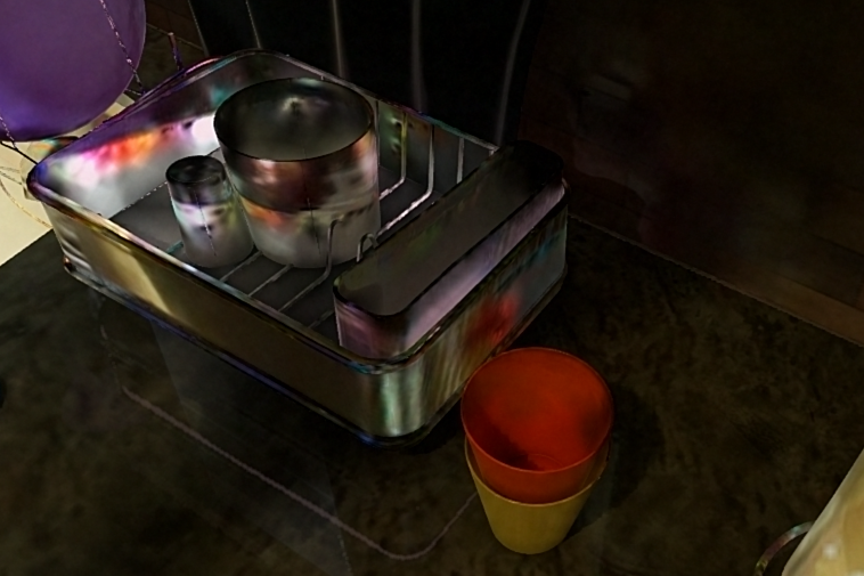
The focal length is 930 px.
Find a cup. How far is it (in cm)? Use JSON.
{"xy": [190, 192], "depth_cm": 63.8}
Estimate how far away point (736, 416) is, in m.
0.669
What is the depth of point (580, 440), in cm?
56.7
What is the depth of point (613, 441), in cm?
64.8
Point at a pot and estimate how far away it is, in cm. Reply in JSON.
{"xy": [284, 186], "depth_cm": 62.9}
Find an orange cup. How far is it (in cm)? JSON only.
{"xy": [527, 396], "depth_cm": 56.9}
